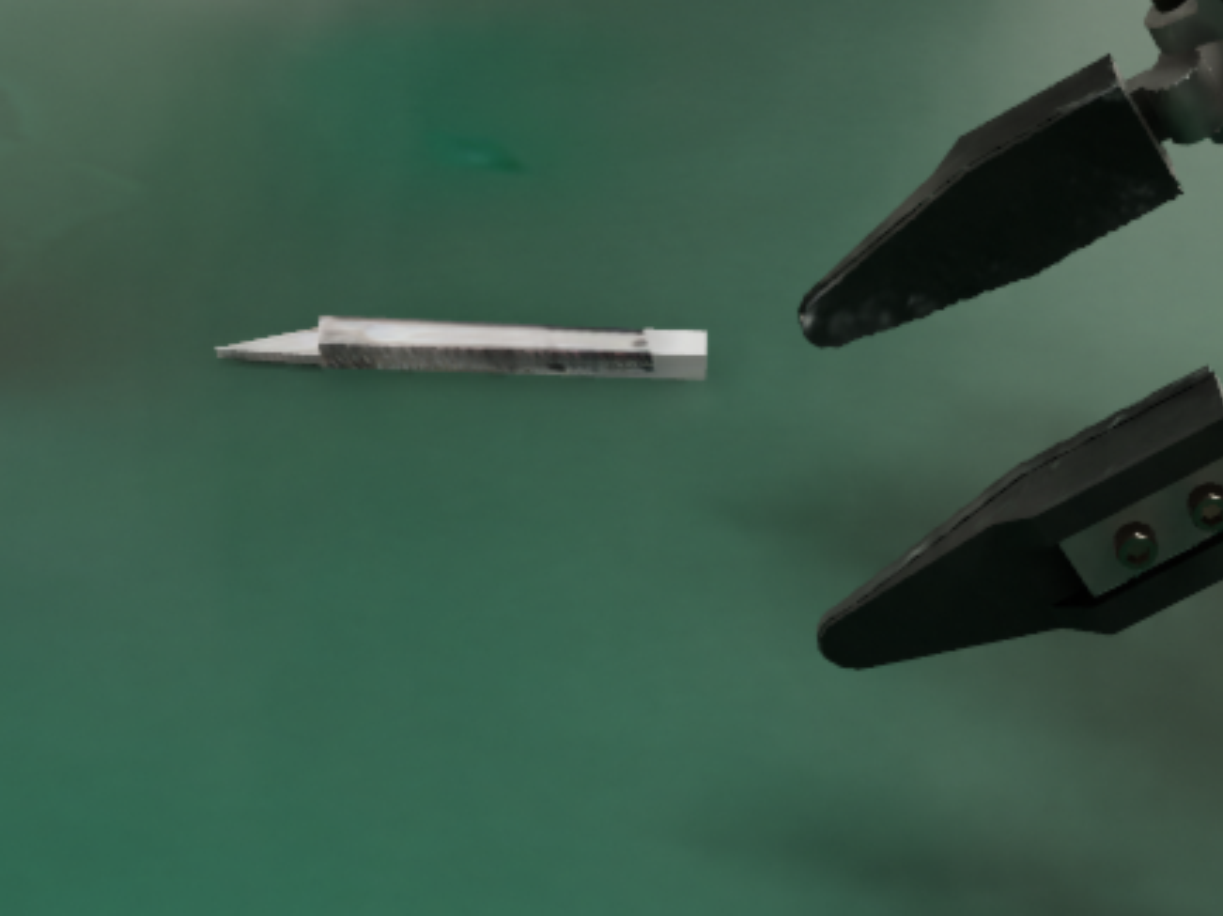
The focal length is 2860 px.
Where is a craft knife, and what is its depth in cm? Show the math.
Location: (638, 350)
Endpoints: (259, 339), (706, 353)
Size in the image = sqrt((706 - 259)^2 + (353 - 339)^2) = 447 px
Real size ≈ 7.9 cm
Depth = focal length * real size / size in the image = 2860 * 7.9 / 447 = 50.5 cm
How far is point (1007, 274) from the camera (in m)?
0.430
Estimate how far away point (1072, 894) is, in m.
0.385
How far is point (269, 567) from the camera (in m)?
0.445
